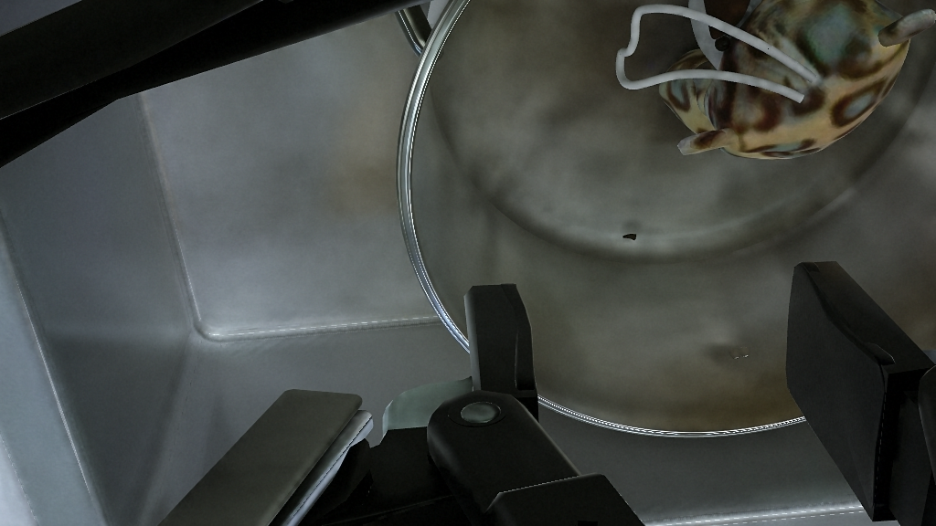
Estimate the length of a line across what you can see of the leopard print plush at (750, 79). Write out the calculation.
Actual span: about 5.0 cm
Opposite edges: (617, 79), (895, 79)
Apparent span = 895 - 617 = 278 px
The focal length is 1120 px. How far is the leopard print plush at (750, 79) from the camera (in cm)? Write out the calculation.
Distance from the camera = focal length * actual span / apparent span = 1120 * 5.0 / 278 = 20.1 cm
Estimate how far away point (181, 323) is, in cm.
27.9
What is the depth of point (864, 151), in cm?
26.6
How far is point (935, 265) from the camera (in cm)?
23.8
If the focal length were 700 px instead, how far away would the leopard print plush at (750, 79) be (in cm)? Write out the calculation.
Distance from the camera = focal length * actual span / apparent span = 700 * 5.0 / 278 = 12.6 cm
